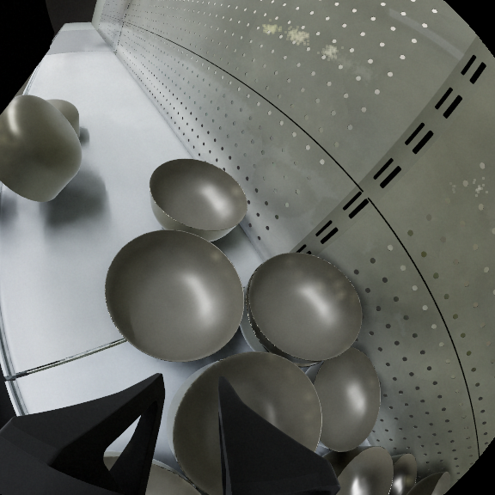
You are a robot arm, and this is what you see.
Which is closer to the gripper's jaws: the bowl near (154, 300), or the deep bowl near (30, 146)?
The bowl
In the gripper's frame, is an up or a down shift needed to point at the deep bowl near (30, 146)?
Up
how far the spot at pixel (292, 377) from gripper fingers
129 millimeters
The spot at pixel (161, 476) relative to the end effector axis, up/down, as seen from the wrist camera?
Down: 120 millimeters
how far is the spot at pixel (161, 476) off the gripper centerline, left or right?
Left: 35 millimeters
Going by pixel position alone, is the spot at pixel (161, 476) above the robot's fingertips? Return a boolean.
False
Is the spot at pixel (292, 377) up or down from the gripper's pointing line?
Down
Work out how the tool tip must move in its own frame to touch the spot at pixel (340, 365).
Right: 166 millimeters, down: 98 millimeters, forward: 134 millimeters
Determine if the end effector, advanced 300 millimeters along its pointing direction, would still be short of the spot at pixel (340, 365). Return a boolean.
False
